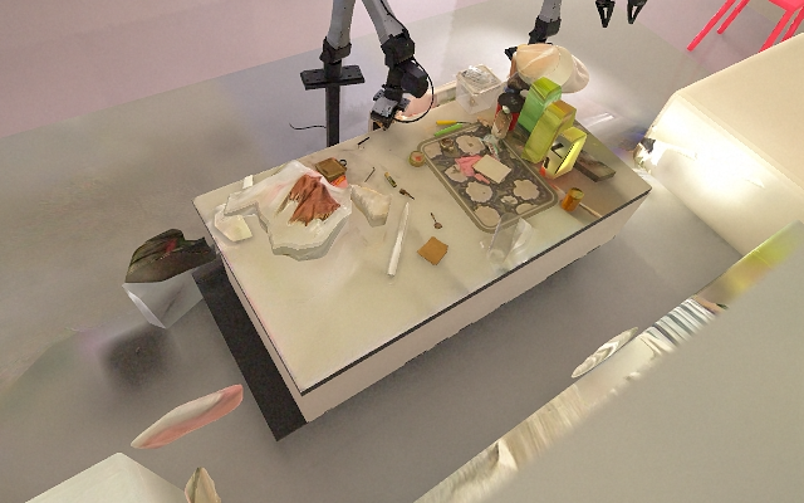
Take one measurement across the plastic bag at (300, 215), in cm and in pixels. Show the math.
Physical size ≈ 29.9 cm
Endpoints: (247, 187), (341, 237)
Size in the image = √((341 − 247)² + (237 − 187)²) = 106 px
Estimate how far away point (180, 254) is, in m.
1.43
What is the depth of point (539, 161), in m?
1.60
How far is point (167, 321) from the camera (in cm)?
158.3
